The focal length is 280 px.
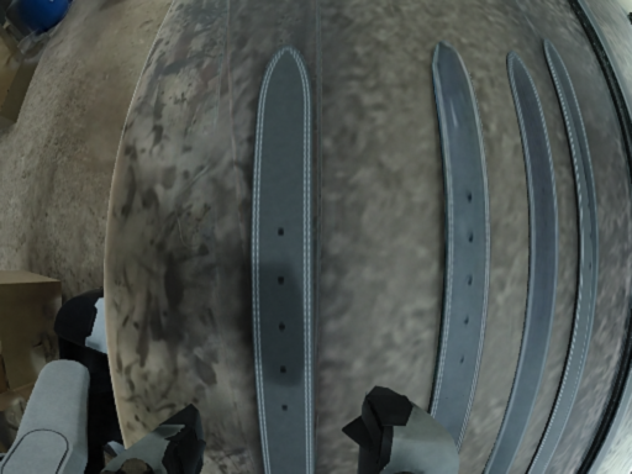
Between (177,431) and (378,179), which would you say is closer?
(177,431)

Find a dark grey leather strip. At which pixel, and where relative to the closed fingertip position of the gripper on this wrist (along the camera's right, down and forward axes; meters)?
(456,298), offset (0.097, -0.042, 0.056)

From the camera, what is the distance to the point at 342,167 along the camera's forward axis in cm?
15.9

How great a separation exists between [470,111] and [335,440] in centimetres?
23.6

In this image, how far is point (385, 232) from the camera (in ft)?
0.514

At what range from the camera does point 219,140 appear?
0.158 meters

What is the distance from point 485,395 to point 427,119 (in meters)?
0.191

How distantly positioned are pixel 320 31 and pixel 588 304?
0.305 meters

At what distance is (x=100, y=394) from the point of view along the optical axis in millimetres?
462

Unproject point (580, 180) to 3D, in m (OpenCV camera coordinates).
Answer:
(0.222, -0.047, 0.156)

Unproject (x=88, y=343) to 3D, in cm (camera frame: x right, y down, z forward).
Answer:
(-62.0, 29.1, 54.3)

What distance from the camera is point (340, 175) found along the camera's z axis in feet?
0.521

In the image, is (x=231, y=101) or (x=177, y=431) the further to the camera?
(x=231, y=101)

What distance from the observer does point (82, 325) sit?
0.556 metres

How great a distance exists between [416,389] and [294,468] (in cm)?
9.7

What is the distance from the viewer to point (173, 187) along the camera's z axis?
156 millimetres

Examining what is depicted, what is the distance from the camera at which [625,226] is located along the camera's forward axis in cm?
16.0
